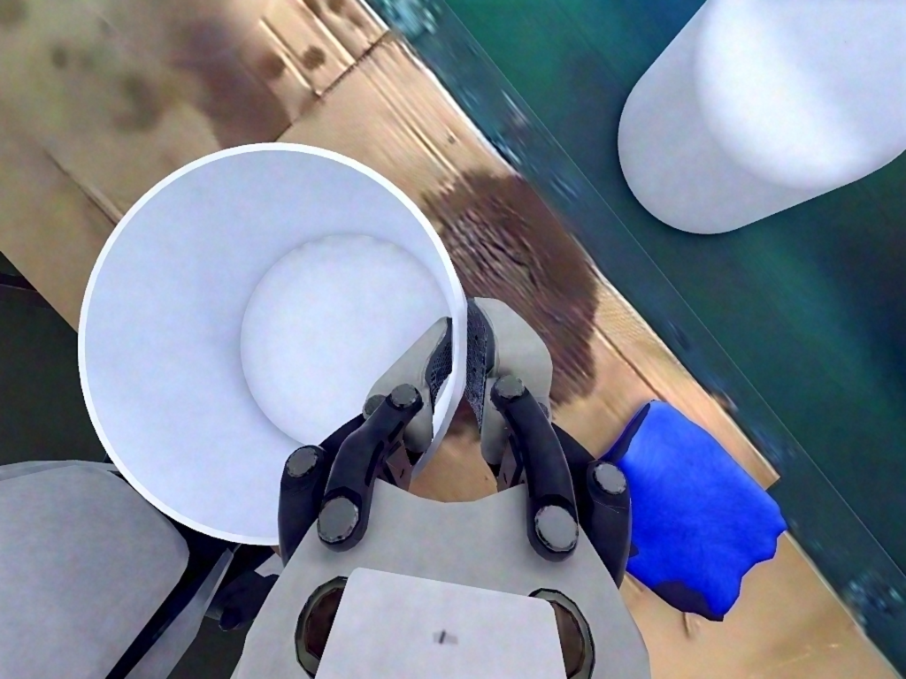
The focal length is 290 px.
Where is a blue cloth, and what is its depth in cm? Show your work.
Position in the image: (713, 500)
Edge pixels: (632, 575), (729, 454)
Apparent span = √((729 - 632)² + (575 - 454)²) = 155 px
Real span ≈ 13.1 cm
Distance = focal length × real span / apparent span = 290 × 13.1 / 155 = 24.5 cm
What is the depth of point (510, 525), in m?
0.06
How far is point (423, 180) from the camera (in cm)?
23.6
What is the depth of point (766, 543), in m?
0.23
